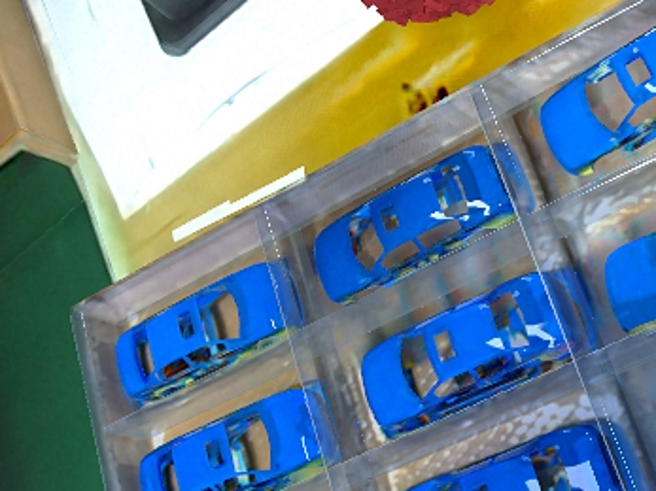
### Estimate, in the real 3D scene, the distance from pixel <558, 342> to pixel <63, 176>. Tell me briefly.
Estimated: 16.4 inches.

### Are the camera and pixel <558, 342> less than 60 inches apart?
Yes.

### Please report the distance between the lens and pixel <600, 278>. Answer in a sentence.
The depth is 27.9 inches.

